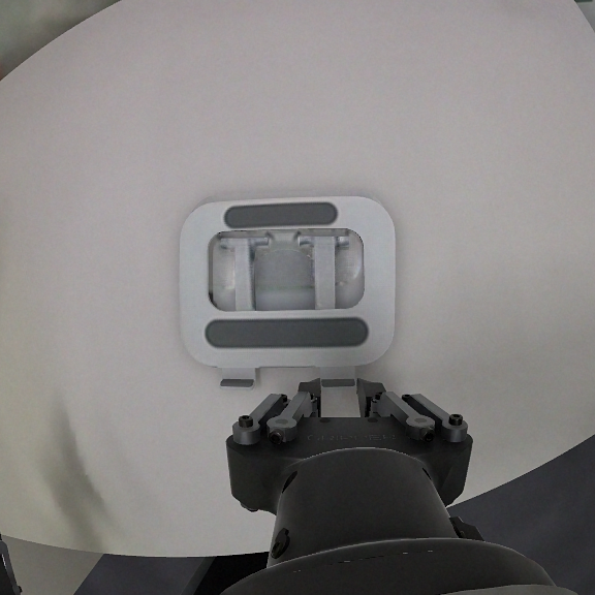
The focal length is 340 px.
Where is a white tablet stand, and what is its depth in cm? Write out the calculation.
Position in the image: (269, 262)
Edges: (179, 290), (394, 290)
Apparent span = 394 − 179 = 215 px
Physical span ≈ 15.1 cm
Distance = focal length × physical span / apparent span = 340 × 15.1 / 215 = 23.9 cm
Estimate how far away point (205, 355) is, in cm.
22.8
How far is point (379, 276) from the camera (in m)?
0.229
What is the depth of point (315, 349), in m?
0.230
